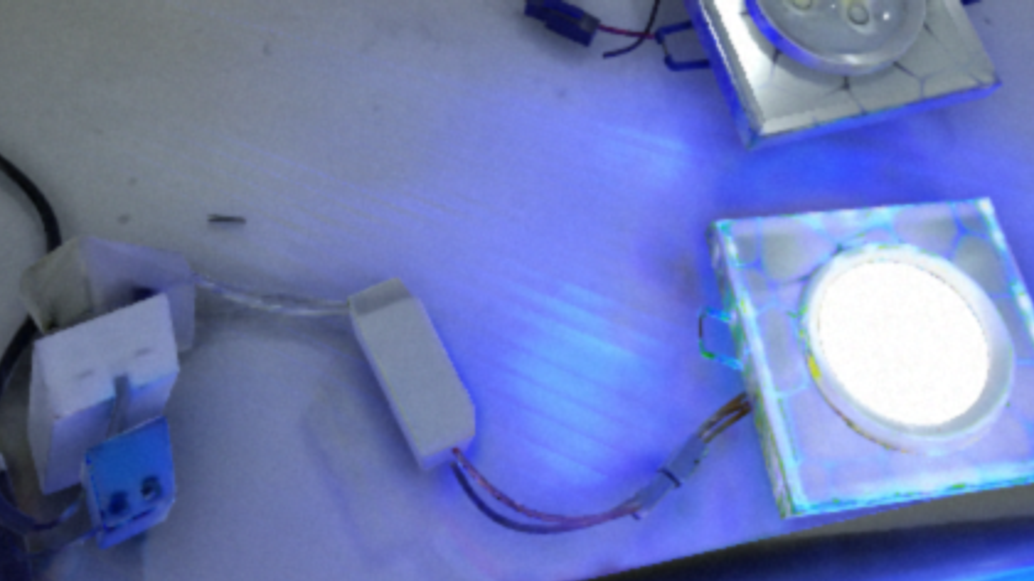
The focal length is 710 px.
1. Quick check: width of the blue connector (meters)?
0.018
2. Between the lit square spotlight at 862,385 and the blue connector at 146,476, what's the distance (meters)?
0.169
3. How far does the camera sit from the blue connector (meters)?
0.146
